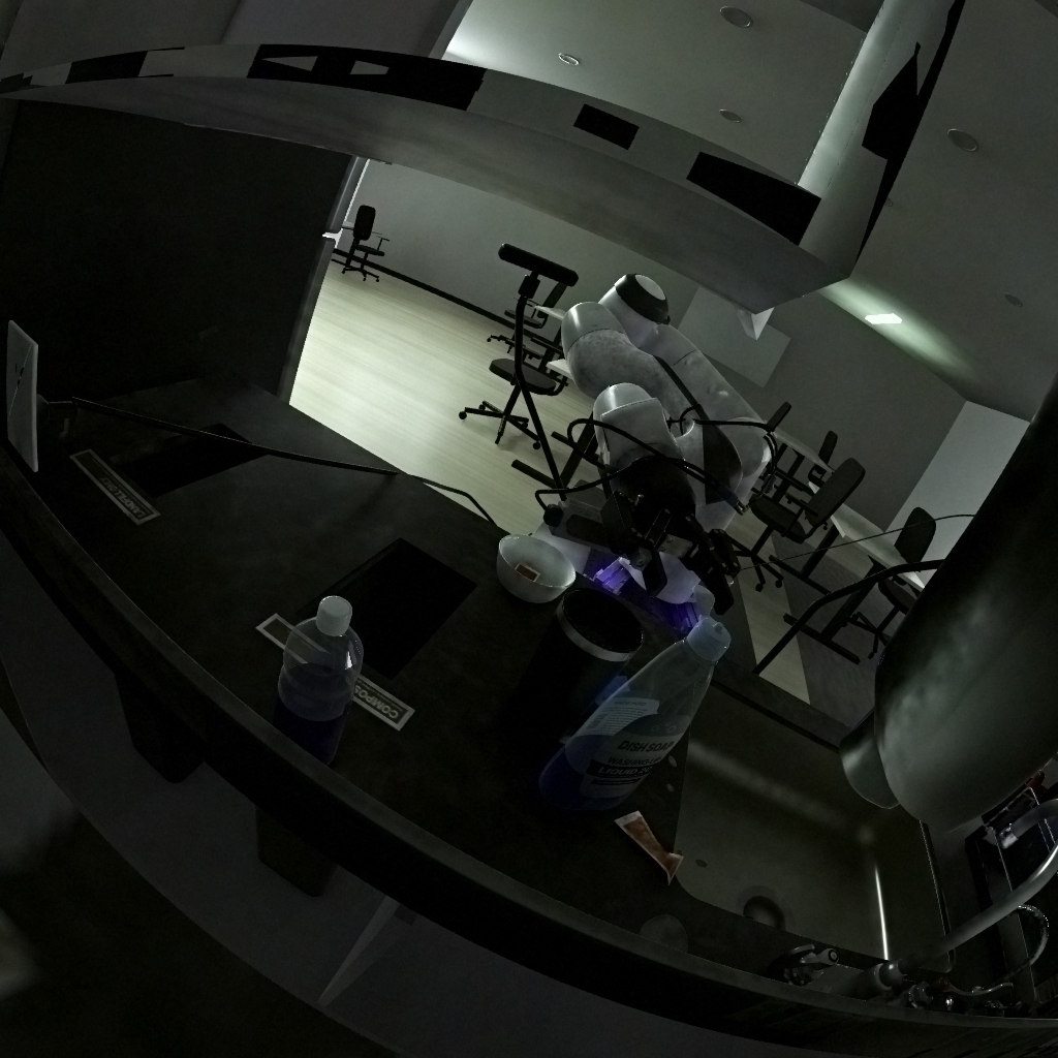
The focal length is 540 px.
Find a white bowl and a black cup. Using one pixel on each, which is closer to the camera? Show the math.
White bowl: pixel (522, 545), depth ~ 80.3 cm
Black cup: pixel (604, 639), depth ~ 53.8 cm
Depths: 53.8 < 80.3
Closer to the camera: black cup
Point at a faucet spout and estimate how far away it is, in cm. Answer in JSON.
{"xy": [939, 946], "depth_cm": 29.1}
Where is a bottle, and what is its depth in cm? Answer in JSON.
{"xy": [590, 782], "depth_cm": 45.0}
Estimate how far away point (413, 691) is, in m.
0.533
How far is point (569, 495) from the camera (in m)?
1.459
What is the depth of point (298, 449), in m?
0.830
